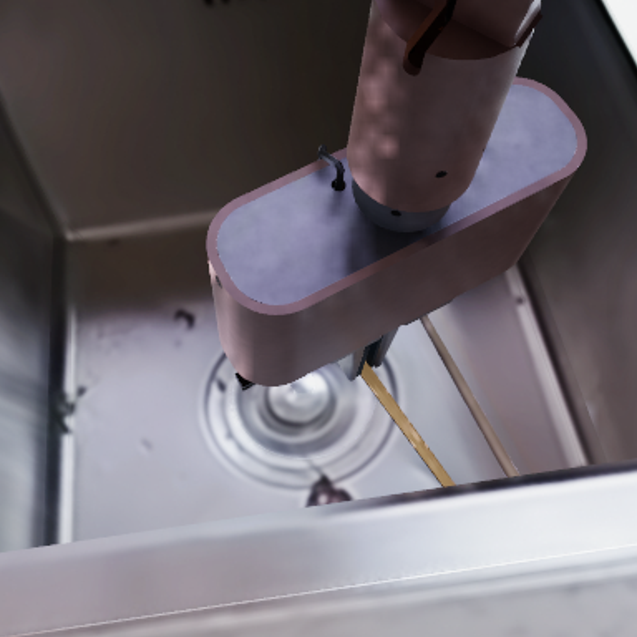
What's the distance to the surface at 60,335 from the camera position (cm)? Format: JSON Answer: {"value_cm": 56}
So how far away from us is the long wooden chopstick located at 387,402 in this picture (cm)? Format: JSON Answer: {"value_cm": 47}
How far is it from the long wooden chopstick located at 387,402 over to the surface at 37,501 (cm)? Format: JSON Answer: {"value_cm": 19}
Is the distance from the camera to the surface at 478,319 smaller than the distance from the camera to the surface at 505,563? Format: JSON Answer: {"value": false}
how far past the surface at 229,340 is the surface at 37,501, depth-wise
Measure in cm. Format: JSON Answer: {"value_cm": 13}
